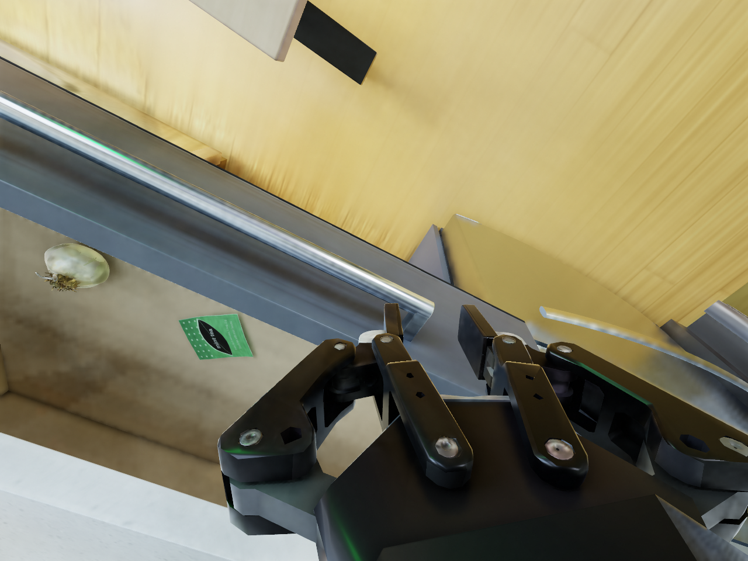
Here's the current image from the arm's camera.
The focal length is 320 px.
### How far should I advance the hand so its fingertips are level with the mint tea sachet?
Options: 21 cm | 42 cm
21 cm

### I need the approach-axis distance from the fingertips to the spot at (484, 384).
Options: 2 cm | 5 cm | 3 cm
5 cm

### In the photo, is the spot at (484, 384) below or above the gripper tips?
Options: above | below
below

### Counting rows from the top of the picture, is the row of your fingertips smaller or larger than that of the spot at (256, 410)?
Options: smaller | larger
smaller

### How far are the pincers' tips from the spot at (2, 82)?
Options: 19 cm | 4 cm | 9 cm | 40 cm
40 cm

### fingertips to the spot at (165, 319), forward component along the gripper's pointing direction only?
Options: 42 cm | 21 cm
21 cm

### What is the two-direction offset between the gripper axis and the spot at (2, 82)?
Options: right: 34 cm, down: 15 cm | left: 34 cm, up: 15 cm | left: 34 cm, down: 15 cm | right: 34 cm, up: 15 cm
left: 34 cm, up: 15 cm

